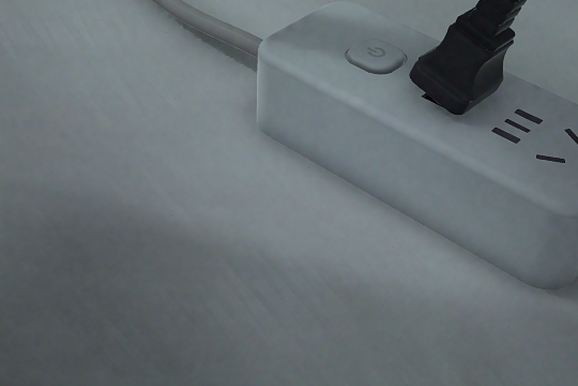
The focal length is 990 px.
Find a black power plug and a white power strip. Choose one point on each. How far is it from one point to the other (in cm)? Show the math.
Black power plug: at (475, 74), depth ≈ 27.7 cm
White power strip: at (315, 87), depth ≈ 29.6 cm
Offset in the image plane ≈ 4.5 cm
Depth offset = 29.6 − 27.7 = 1.9 cm
Distance = √(offset in the image plane² + depth offset²) = √(4.5² + 1.9²) = 4.9 cm
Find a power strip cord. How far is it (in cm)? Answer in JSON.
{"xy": [227, 35], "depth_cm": 35.0}
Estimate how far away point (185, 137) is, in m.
0.319
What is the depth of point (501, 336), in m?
0.260
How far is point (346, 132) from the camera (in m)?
0.296
